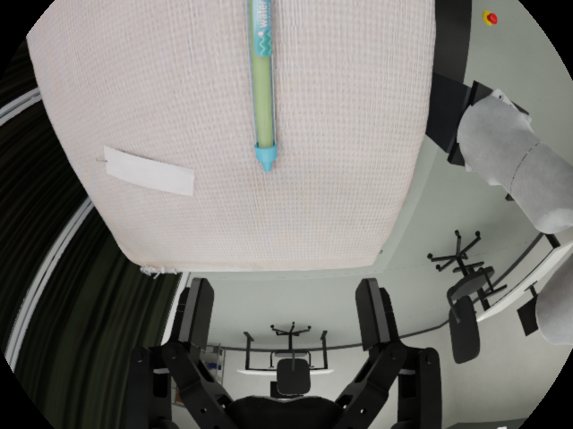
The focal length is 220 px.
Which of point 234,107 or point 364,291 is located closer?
point 364,291

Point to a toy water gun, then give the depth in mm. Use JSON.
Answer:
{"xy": [263, 147], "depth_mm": 301}

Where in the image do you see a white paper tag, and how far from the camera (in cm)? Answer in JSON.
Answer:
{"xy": [122, 166], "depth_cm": 33.7}

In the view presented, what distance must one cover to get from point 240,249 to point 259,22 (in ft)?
1.53

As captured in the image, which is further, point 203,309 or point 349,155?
point 349,155

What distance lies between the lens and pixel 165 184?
374 millimetres

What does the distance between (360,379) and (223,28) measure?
367mm

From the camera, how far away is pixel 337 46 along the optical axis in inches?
8.74

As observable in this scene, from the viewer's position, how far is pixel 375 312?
92mm

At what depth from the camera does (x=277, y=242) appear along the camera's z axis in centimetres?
50.2

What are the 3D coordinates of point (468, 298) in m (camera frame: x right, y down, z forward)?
(1.438, 0.668, 1.202)

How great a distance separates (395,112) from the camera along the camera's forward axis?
0.934 feet

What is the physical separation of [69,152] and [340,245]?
687mm

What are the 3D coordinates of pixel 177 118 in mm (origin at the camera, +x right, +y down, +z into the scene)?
(-171, -151, 290)

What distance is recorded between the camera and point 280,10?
0.19 meters

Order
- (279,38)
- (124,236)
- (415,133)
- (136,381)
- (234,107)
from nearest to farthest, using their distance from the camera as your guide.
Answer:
(136,381) → (279,38) → (234,107) → (415,133) → (124,236)

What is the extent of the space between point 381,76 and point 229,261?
53.3 centimetres

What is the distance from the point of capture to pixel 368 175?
37.1 centimetres

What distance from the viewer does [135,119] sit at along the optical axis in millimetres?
280
